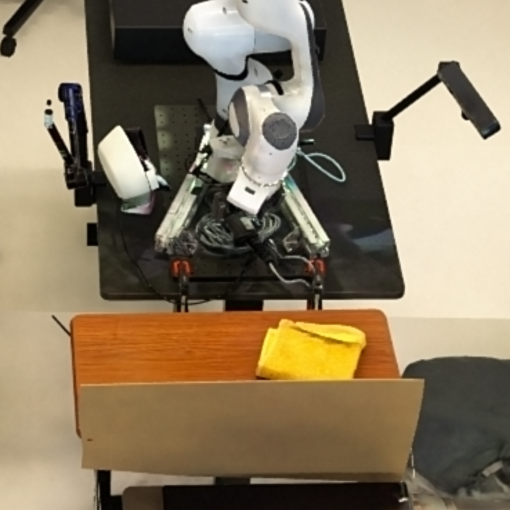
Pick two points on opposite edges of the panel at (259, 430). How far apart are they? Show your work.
Physical size ~ 59.6 cm
Edge pixels: (80, 430), (416, 430)
Size in pixels = 416 - 80 = 336 px
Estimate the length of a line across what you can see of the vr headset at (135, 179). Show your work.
Physical size ~ 17.8 cm
Edge pixels: (111, 131), (151, 209)
Size in pixels = sqrt((151 - 111)**2 + (209 - 131)**2) = 88 px
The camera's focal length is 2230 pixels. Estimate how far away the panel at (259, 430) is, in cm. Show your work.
Depth = focal length * physical size / size in pixels = 2230 * 59.6 / 336 = 395.6 cm
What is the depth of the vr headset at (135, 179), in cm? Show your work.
Depth = focal length * physical size / size in pixels = 2230 * 17.8 / 88 = 451.1 cm
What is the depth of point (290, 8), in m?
4.079
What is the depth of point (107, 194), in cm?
458.3
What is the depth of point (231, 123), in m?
4.220
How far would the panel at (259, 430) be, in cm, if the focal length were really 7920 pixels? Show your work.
Depth = focal length * physical size / size in pixels = 7920 * 59.6 / 336 = 1404.9 cm
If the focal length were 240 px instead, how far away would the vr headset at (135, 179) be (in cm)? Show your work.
Depth = focal length * physical size / size in pixels = 240 * 17.8 / 88 = 48.5 cm
